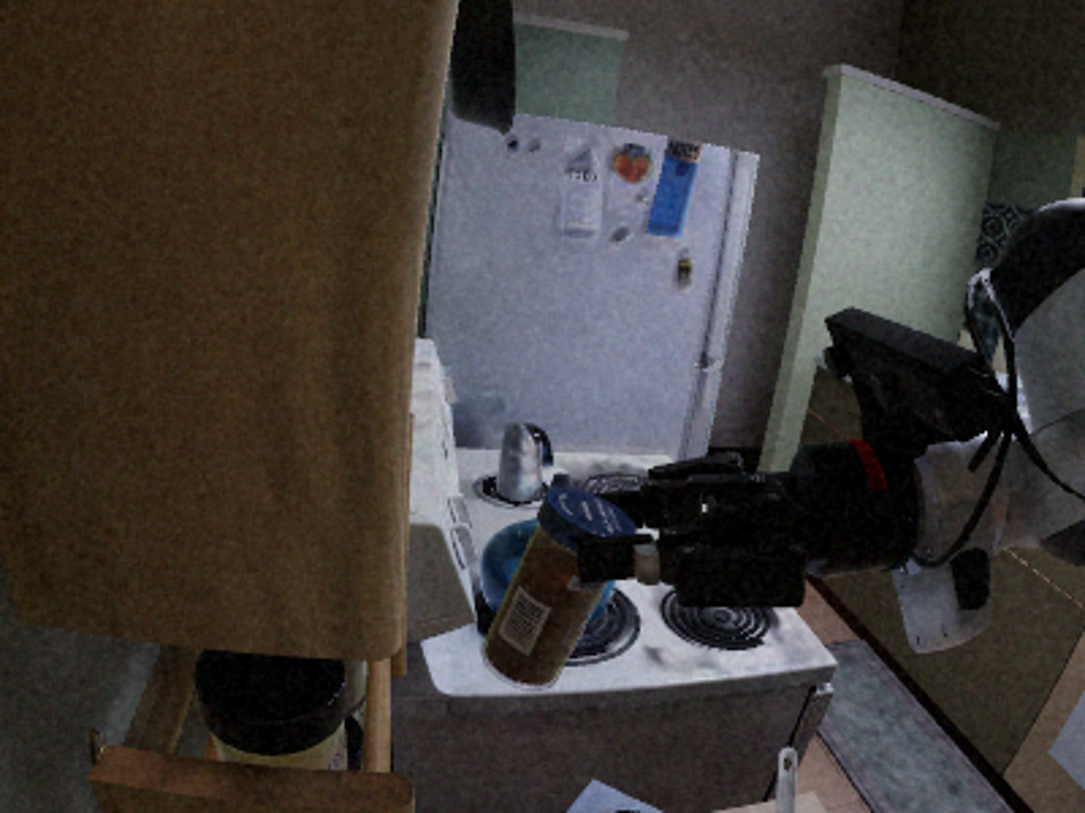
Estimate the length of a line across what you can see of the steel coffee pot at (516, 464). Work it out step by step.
Real size ≈ 14.8 cm
Edges: (520, 501), (531, 422)
Apparent size = √((531 - 520)² + (501 - 422)²) = 80 px
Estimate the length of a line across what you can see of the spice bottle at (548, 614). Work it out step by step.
Real size ≈ 4.5 cm
Edges: (504, 594), (582, 630)
Apparent size = √((582 - 504)² + (630 - 594)²) = 86 px
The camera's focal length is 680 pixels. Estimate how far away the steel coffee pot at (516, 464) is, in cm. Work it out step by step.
Distance from the camera = focal length · real size / apparent size = 680 · 14.8 / 80 = 125.8 cm
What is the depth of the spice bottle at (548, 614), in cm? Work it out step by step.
Distance from the camera = focal length · real size / apparent size = 680 · 4.5 / 86 = 35.6 cm
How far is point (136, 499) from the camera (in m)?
0.117
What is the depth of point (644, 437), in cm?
163.6
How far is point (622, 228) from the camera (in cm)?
146.2
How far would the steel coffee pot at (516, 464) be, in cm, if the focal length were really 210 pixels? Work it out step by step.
Distance from the camera = focal length · real size / apparent size = 210 · 14.8 / 80 = 38.9 cm
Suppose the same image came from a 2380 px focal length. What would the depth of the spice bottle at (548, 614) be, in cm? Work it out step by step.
Distance from the camera = focal length · real size / apparent size = 2380 · 4.5 / 86 = 124.5 cm
